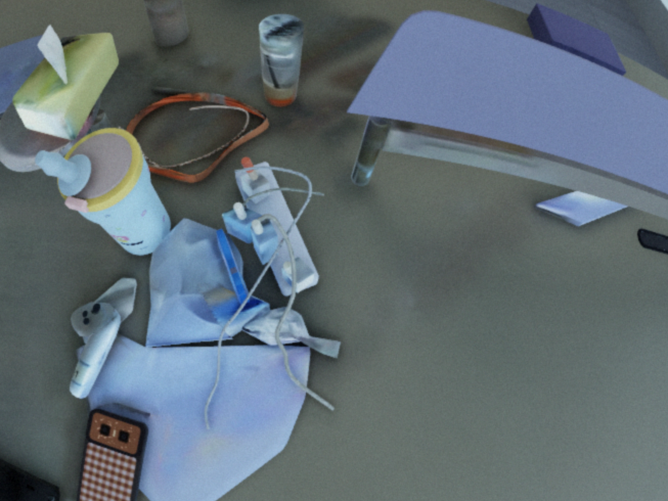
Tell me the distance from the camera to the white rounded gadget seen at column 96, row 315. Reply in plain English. The white rounded gadget seen at column 96, row 315 sits 458 mm from the camera.
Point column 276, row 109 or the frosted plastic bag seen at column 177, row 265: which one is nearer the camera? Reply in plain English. Weighing point column 276, row 109 against the frosted plastic bag seen at column 177, row 265 for camera distance, the nearer is the frosted plastic bag seen at column 177, row 265.
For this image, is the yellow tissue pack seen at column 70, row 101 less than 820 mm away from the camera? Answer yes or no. Yes
